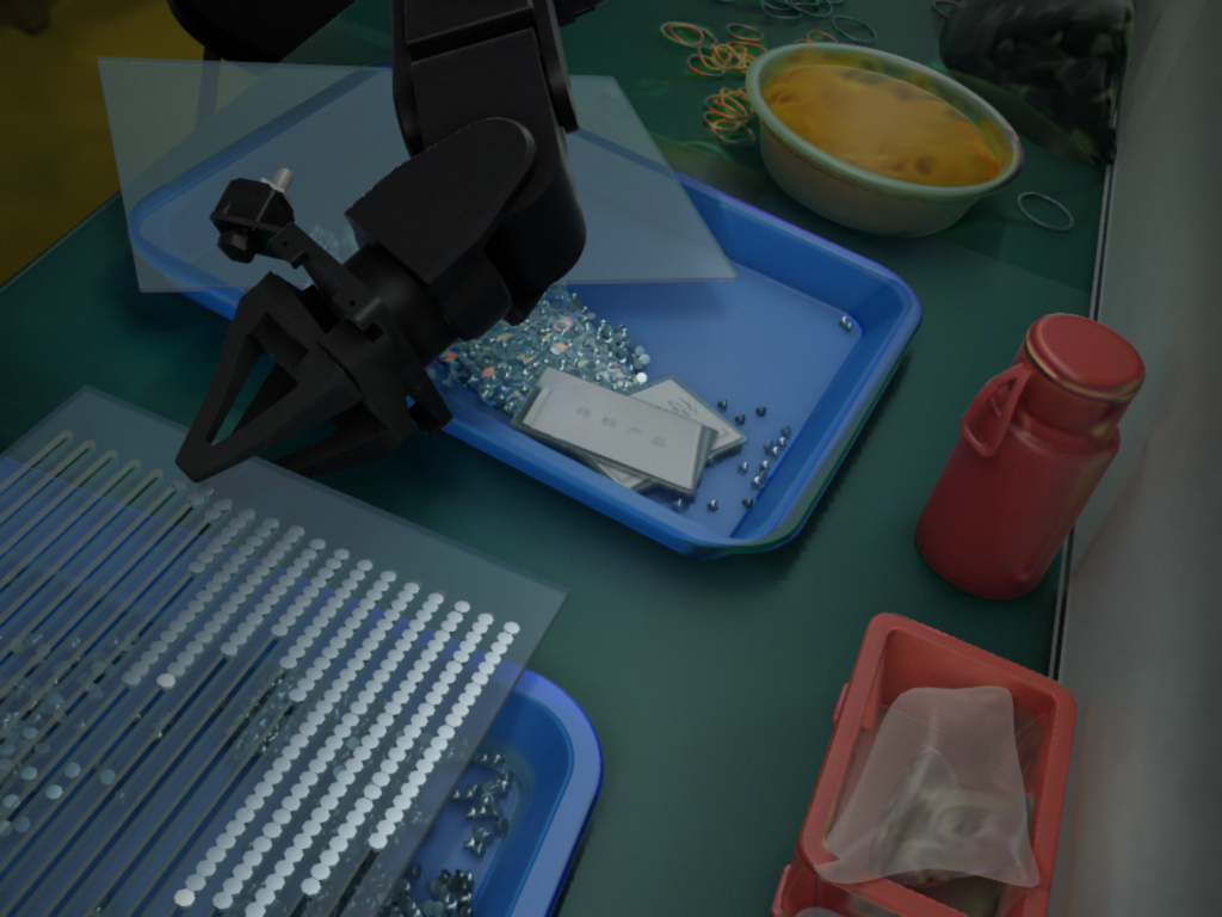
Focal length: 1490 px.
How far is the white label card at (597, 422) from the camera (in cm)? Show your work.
True size ≈ 10.0 cm
Edges: (526, 395), (705, 464)
Apparent size = √((705 − 526)² + (464 − 395)²) = 192 px
Depth = focal length × true size / apparent size = 1490 × 10.0 / 192 = 77.6 cm
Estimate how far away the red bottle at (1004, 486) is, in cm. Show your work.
True size ≈ 7.0 cm
Edges: (950, 454), (1072, 527)
Apparent size = √((1072 − 950)² + (527 − 454)²) = 142 px
Depth = focal length × true size / apparent size = 1490 × 7.0 / 142 = 73.5 cm
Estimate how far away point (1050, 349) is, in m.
0.69
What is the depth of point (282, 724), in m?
0.60
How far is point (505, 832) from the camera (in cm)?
59.4
